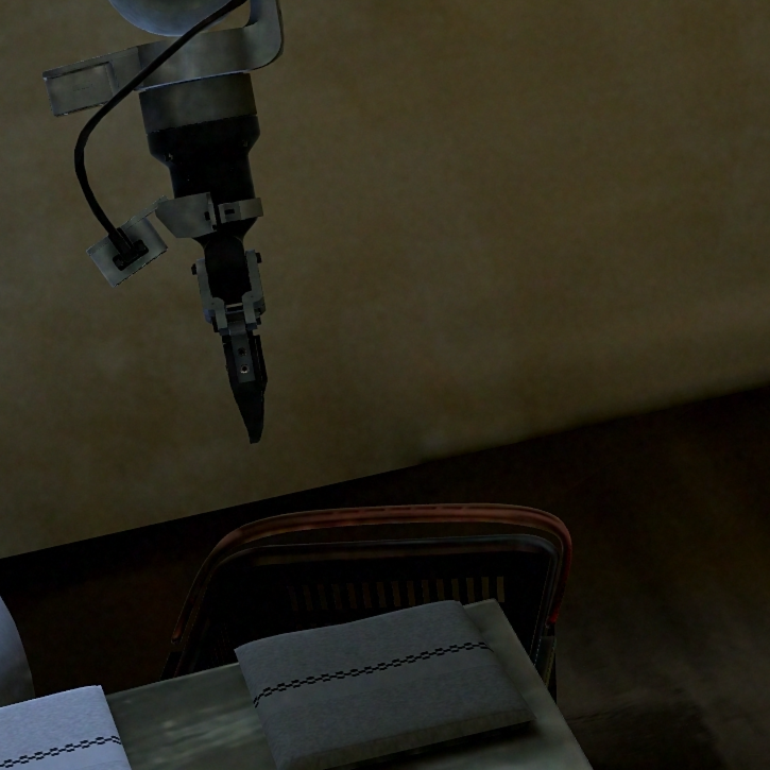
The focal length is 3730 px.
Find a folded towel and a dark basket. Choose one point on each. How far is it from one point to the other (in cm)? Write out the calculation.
Folded towel: at (417, 655), depth ≈ 213.3 cm
Dark basket: at (536, 598), depth ≈ 268.6 cm
Gap across the image ≈ 10.0 cm
Depth gap = 268.6 - 213.3 = 55.3 cm
Total distance = √(gap across the image² + depth gap²) = √(10.0² + 55.3²) = 56.2 cm
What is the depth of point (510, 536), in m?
2.68
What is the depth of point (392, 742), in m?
2.06
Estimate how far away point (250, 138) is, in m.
2.26
